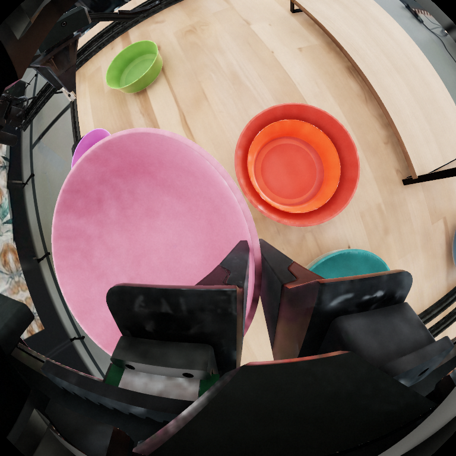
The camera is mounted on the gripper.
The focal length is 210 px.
left/right + up/down from the tool axis to the small orange bowl at (275, 164)
Answer in a sentence.
It needs 0.047 meters to the right and 0.023 meters up.
How far forward along the tool axis does the green bowl at (144, 63) sit relative to the gripper's fingertips? Tell me briefly.
0.321 meters forward.
Find: distance between gripper tips and the wooden shelf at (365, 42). Tell me briefly.
Roughly 0.397 meters.
I need to point straight at the green bowl at (144, 63). How much left/right, how much up/down? Answer in a sentence.
Slide 0.192 meters to the left and 0.234 meters up.
Along the gripper's pointing direction, would the small orange bowl at (275, 164) lie beyond a 0.1 meters advance? True or false?
true
